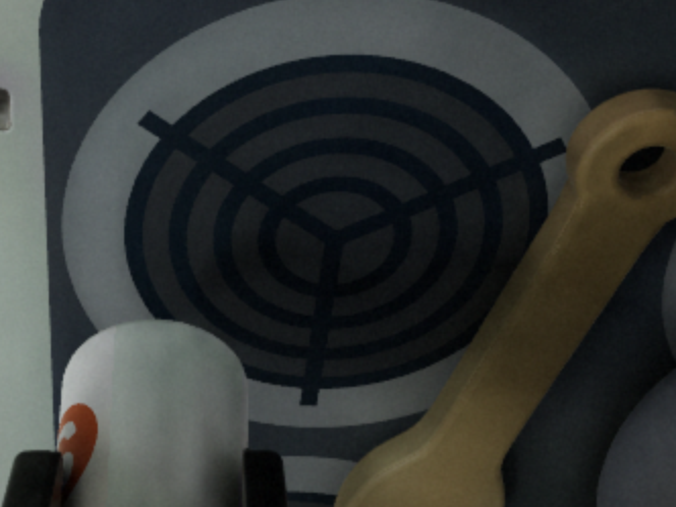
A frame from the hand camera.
Is the separation between the wooden spoon @ [412, 489] and the camera under 500 mm? Write 1 for yes and 0 for no.
Answer: 1
Which of point [642, 121] or point [550, 332] is the shorter distance from the camera?
Answer: Point [642, 121].
How far does the wooden spoon @ [412, 489] sit from point [341, 94]?
Answer: 108 mm.
Is it point [159, 233] or point [491, 475] that's closer to the camera?
Answer: Point [159, 233].
